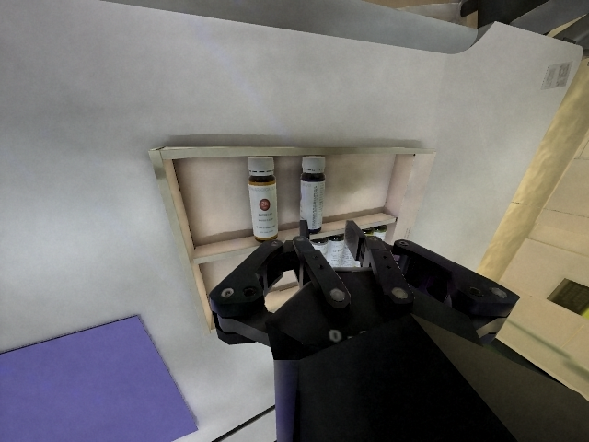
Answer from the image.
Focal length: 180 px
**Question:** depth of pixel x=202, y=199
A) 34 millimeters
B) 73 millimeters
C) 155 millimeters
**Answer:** C) 155 millimeters

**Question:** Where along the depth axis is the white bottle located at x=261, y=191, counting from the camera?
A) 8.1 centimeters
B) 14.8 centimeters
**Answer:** B) 14.8 centimeters

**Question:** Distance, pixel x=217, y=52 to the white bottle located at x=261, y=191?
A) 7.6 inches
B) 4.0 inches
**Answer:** B) 4.0 inches

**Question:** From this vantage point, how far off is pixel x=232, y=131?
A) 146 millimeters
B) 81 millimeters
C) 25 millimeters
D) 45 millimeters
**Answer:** A) 146 millimeters

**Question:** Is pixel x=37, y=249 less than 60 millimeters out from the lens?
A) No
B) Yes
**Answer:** A) No

